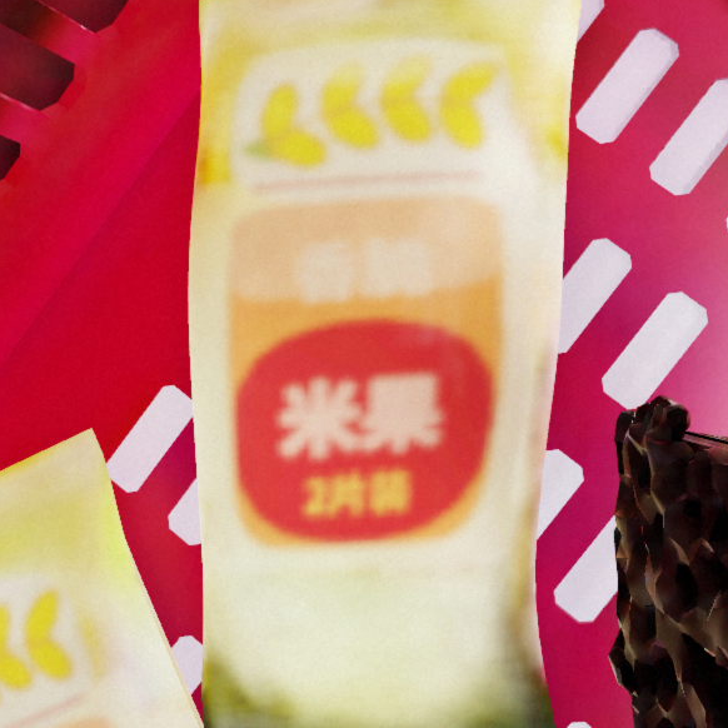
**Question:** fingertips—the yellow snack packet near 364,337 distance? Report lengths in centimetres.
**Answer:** 5.8

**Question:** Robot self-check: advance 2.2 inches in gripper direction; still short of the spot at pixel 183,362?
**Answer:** yes

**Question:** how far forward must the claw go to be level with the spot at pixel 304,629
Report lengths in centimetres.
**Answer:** 4.5

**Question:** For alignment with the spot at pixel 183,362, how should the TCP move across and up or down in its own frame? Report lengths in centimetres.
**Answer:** left: 0.5 / down: 2.6

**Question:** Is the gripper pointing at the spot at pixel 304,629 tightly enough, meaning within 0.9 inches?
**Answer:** no

